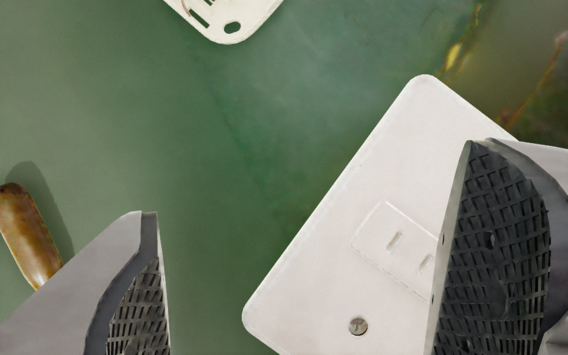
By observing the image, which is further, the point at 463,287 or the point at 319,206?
the point at 319,206

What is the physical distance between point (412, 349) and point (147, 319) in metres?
0.14

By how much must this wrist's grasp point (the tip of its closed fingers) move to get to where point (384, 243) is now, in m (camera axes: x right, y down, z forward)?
(0.033, 0.014, 0.092)

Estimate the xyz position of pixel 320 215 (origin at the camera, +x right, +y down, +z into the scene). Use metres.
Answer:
(0.013, 0.014, 0.192)

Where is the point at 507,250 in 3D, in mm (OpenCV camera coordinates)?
(27, 9, 64)

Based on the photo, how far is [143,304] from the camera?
0.08m

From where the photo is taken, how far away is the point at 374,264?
193 millimetres

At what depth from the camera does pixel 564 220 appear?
5.3cm

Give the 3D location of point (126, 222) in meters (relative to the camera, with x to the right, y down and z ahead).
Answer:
(-0.025, 0.007, 0.083)

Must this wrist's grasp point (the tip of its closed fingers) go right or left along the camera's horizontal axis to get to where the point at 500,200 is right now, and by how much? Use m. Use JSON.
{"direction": "right", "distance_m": 0.023}

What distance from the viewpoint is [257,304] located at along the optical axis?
19.4 cm

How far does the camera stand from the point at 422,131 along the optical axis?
0.622 feet

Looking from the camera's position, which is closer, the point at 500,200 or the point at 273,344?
the point at 500,200

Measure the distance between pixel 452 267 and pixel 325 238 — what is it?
0.383 ft

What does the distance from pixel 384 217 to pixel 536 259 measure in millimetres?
135

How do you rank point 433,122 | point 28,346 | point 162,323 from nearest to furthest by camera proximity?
point 28,346 → point 162,323 → point 433,122

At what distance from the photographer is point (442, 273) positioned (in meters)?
0.08

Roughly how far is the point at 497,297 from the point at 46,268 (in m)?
0.21

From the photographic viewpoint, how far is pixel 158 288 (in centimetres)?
7.9

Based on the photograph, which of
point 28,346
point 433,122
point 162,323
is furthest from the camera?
point 433,122

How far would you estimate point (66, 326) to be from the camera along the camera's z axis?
0.211 ft

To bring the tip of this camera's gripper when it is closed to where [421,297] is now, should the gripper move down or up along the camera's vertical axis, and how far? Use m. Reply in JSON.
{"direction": "down", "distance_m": 0.033}

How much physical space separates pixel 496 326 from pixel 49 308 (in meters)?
0.06

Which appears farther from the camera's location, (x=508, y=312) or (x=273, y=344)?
(x=273, y=344)

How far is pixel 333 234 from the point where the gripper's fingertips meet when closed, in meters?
0.10

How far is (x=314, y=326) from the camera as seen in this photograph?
0.638 ft

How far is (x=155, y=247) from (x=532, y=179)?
5.1cm
